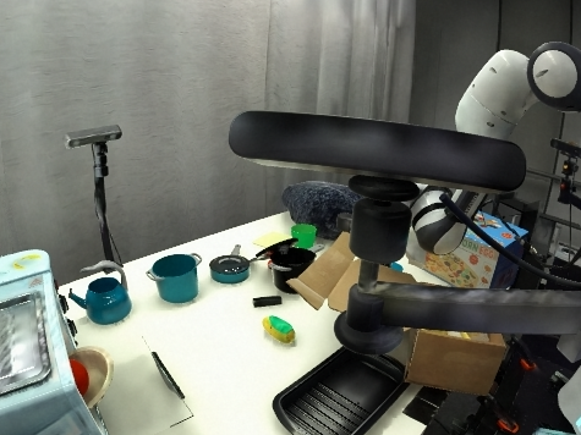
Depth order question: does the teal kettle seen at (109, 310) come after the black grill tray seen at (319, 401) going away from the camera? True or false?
True
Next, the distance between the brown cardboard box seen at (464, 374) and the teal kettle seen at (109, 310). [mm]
736
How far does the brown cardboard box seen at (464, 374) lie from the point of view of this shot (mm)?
488
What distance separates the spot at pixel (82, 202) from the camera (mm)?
1056
